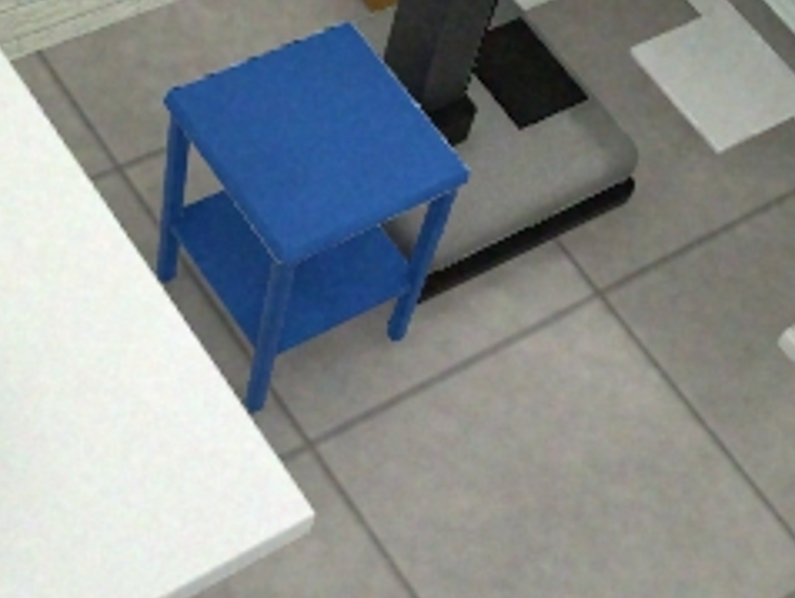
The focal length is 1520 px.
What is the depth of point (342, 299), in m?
2.32
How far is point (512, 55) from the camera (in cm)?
258.5
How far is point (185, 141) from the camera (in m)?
2.17
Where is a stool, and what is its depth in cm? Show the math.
Location: (305, 105)
Endpoints: (234, 63), (360, 317)
Apparent span = √((360 − 234)² + (317 − 63)²) = 284 px
Real span ≈ 42.9 cm
Distance from the camera = focal length × real span ÷ apparent span = 1520 × 42.9 ÷ 284 = 229.6 cm
